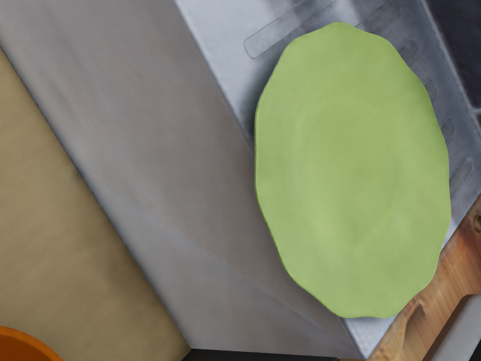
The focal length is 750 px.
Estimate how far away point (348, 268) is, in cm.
23.6
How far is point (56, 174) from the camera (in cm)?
27.7
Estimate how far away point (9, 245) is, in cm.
26.0
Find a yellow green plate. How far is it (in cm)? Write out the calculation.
Location: (345, 222)
Edge pixels: (352, 25), (352, 318)
Apparent span = 318 − 25 = 293 px
True span ≈ 9.3 cm
Depth = focal length × true span ÷ apparent span = 750 × 9.3 ÷ 293 = 23.8 cm
